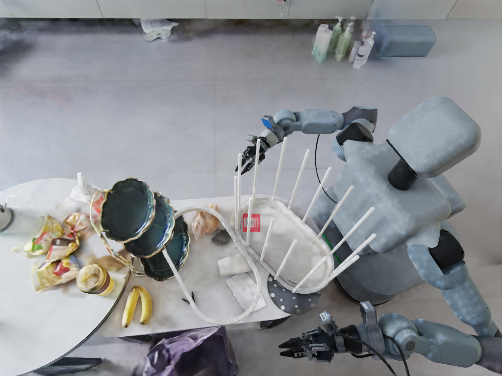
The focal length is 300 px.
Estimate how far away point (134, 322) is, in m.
1.019
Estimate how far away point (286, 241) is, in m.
1.186
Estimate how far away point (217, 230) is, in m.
1.201
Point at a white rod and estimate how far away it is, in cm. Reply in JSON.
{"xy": [345, 266], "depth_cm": 80.6}
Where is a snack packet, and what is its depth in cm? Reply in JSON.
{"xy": [47, 272], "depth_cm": 102.0}
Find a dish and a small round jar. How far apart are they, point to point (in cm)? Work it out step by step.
Dish: at (134, 208), depth ≈ 87.1 cm
Small round jar: at (98, 286), depth ≈ 91.8 cm
Gap in the image plane ≈ 27.4 cm
Depth gap = 91.8 − 87.1 = 4.7 cm
Distance = √(gap in the image plane² + depth gap²) = √(27.4² + 4.7²) = 27.8 cm
